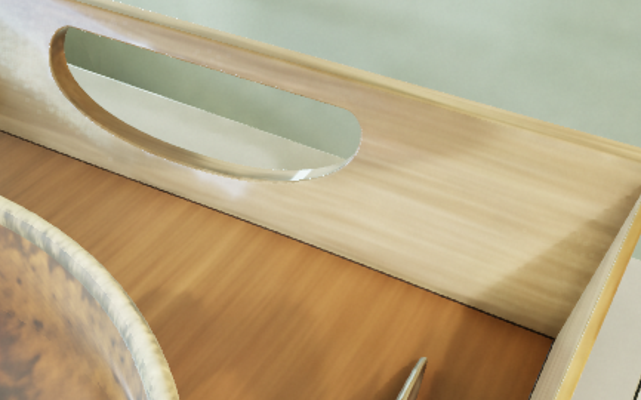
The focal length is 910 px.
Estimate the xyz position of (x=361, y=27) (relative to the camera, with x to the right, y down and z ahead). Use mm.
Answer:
(21, -96, 527)

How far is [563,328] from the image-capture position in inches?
12.94

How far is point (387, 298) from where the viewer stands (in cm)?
33.9

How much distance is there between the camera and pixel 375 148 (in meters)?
0.346

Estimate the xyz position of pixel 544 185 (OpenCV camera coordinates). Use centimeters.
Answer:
(7.4, -0.4, 32.8)

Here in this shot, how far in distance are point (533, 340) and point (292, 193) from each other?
0.334ft

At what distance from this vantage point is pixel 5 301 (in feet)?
0.901

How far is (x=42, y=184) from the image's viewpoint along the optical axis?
37.1cm

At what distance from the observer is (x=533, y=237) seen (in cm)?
33.2

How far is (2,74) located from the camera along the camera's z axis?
0.398 metres

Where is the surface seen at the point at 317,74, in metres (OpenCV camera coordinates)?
(-0.002, -0.047, 0.349)

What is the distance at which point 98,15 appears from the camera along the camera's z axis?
0.377 m

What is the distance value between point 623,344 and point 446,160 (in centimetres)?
9.2

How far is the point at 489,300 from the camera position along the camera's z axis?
33.9 cm
